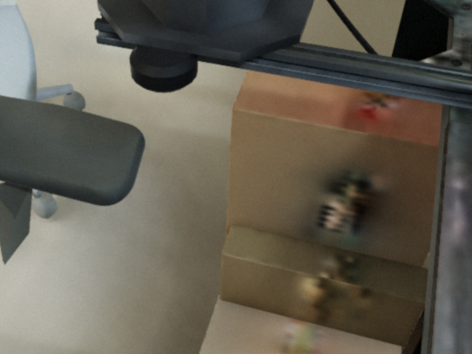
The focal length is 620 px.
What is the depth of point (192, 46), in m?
0.460
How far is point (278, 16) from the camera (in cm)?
48.3
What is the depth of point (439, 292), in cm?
34.6
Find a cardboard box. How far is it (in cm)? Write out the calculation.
Location: (366, 280)
Edge pixels: (221, 264), (422, 310)
Apparent size = sqrt((422 - 221)^2 + (310 - 264)^2) = 206 px
True size ≈ 23.9 cm
Depth = focal length * true size / apparent size = 620 * 23.9 / 206 = 71.9 cm
